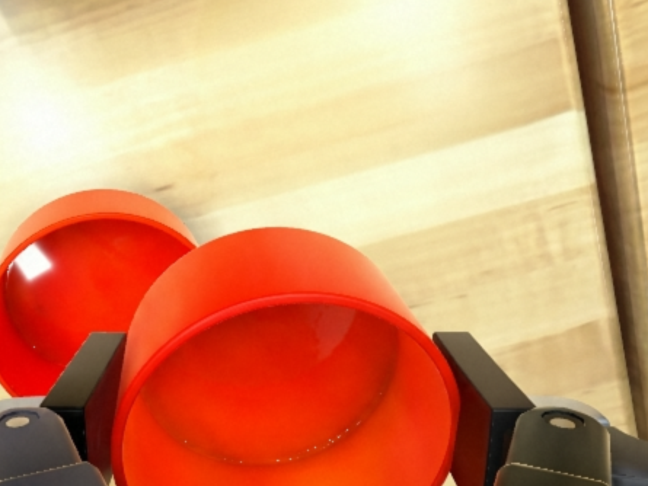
Pixel (554, 156) is how far from the red measuring cup @ (299, 331)? [centimeters]

14.5 cm

Let me check the distance from pixel (280, 120) to pixel (332, 447). [centimeters]

12.1 cm

How far do you reckon pixel (609, 53) is from pixel (615, 217)? [centimeters]

6.1 cm

What is the depth separation between the red measuring cup @ (299, 331) and pixel (511, 243), the farther of the two? [centimeters]

11.0 cm

Estimate the true distance between pixel (511, 243) and pixel (318, 448). [centimeters]

12.9 cm

Along the viewing direction, how far away is pixel (615, 217)? [centimeters]

26.5 cm

What is the distance between the camera and pixel (332, 447)? [centimeters]

15.6 cm

